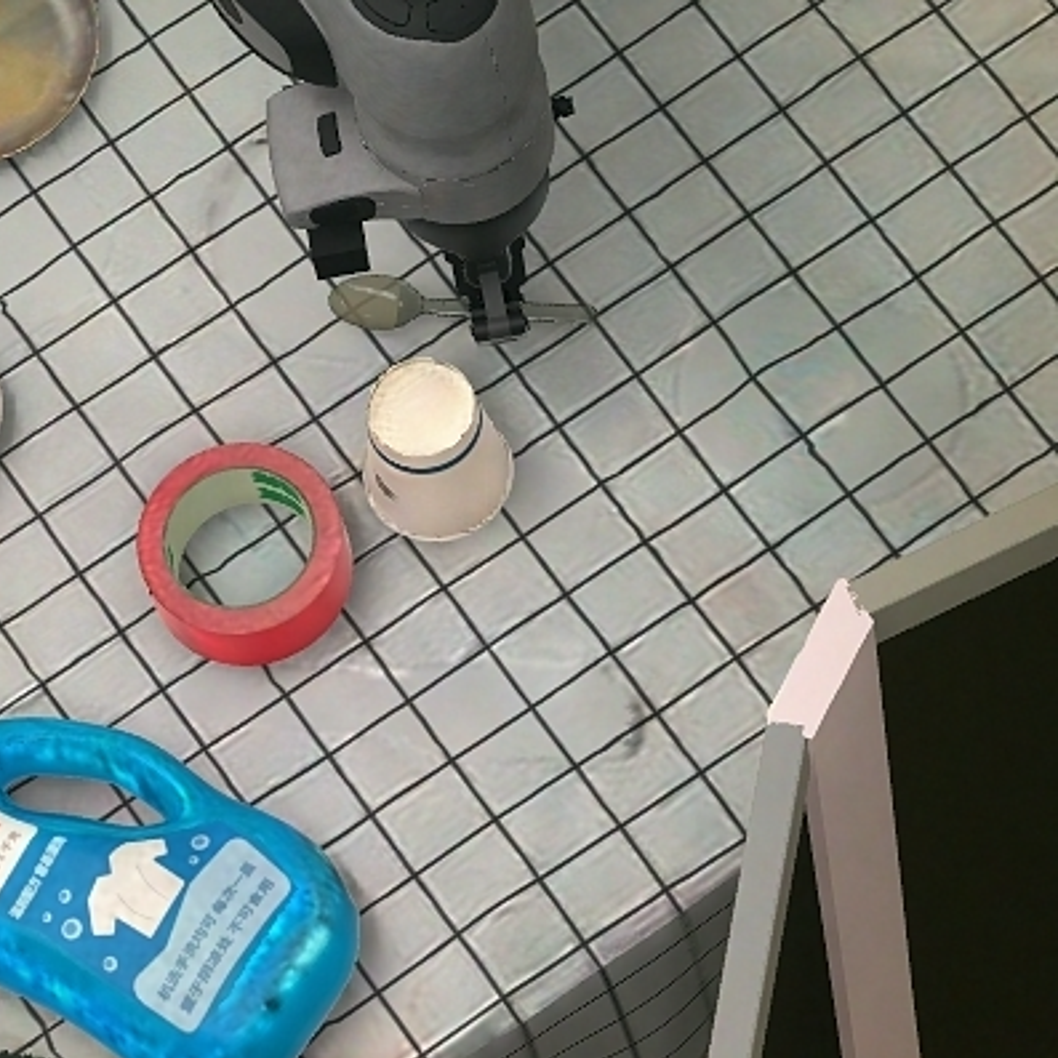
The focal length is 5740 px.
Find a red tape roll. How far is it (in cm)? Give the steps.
Position in the image: (257, 465)
Edges: (209, 448), (280, 660)
Size in pixels = √((280 - 209)² + (660 - 448)²) = 224 px
Physical size ≈ 10.8 cm
Distance = focal length × physical size / size in pixels = 5740 × 10.8 / 224 = 276.8 cm
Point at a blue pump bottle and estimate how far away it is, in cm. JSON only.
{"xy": [214, 902], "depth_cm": 265.7}
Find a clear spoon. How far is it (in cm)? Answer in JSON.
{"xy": [382, 297], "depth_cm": 283.1}
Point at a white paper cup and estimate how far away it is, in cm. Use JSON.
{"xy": [443, 433], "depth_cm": 271.4}
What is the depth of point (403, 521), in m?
2.772
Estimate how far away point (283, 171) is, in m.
2.634
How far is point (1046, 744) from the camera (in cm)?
211.0
